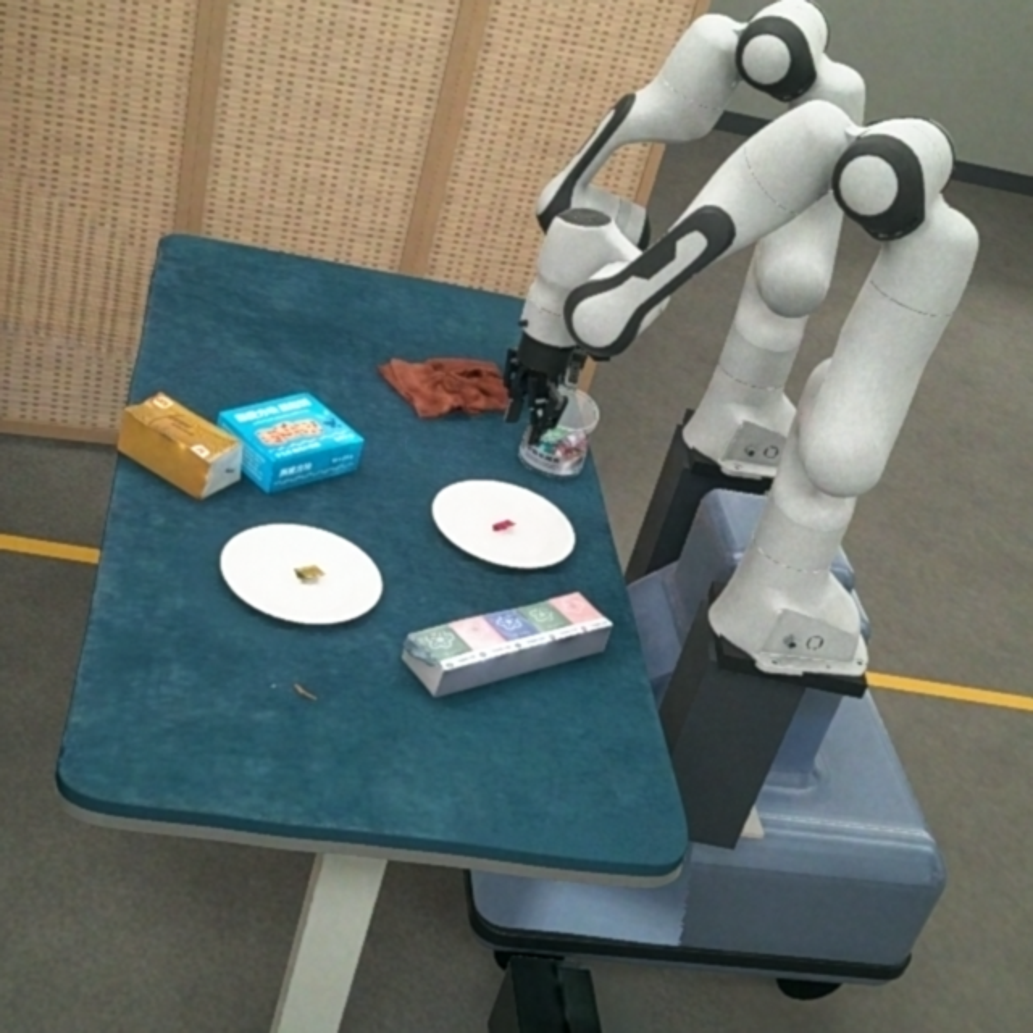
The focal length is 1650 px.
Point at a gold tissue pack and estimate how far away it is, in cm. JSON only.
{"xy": [205, 451], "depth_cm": 218.9}
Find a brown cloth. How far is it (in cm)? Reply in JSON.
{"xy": [454, 384], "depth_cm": 261.8}
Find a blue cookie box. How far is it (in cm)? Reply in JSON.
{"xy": [280, 449], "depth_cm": 226.7}
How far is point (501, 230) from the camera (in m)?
3.404
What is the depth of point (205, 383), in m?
2.466
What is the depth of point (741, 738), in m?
2.279
